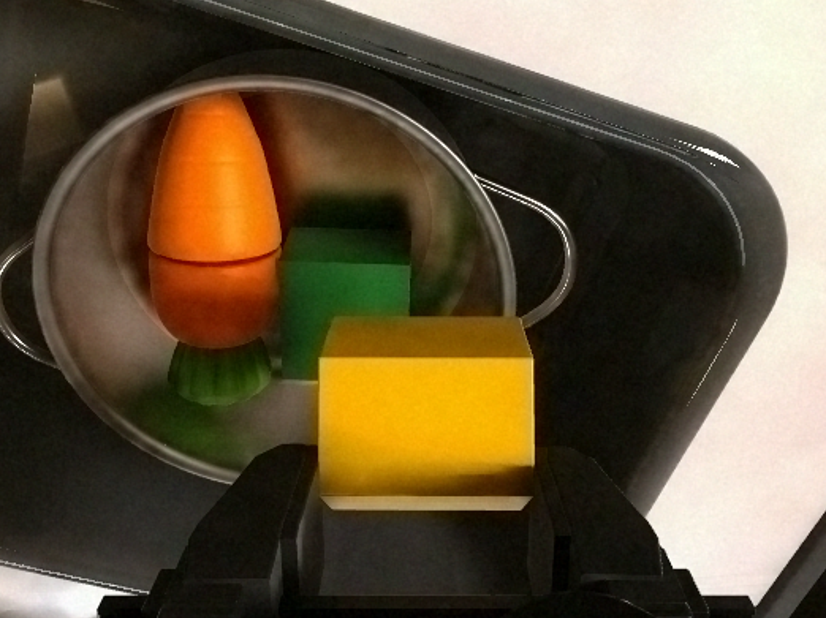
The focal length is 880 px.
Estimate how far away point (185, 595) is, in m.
0.123
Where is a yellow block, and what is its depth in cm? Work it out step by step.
Position in the image: (464, 448)
Endpoints: (318, 413), (533, 413)
Span in the image = 533 - 318 = 215 px
Real span ~ 3.9 cm
Distance = focal length * real span / span in the image = 880 * 3.9 / 215 = 16.0 cm
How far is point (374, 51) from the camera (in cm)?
18.4
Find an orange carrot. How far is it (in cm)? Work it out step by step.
Position in the image: (204, 163)
Endpoints: (153, 193), (267, 171)
Span in the image = sqrt((267 - 153)**2 + (193 - 171)**2) = 116 px
Real span ~ 3.1 cm
Distance = focal length * real span / span in the image = 880 * 3.1 / 116 = 23.5 cm
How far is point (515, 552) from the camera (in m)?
0.284
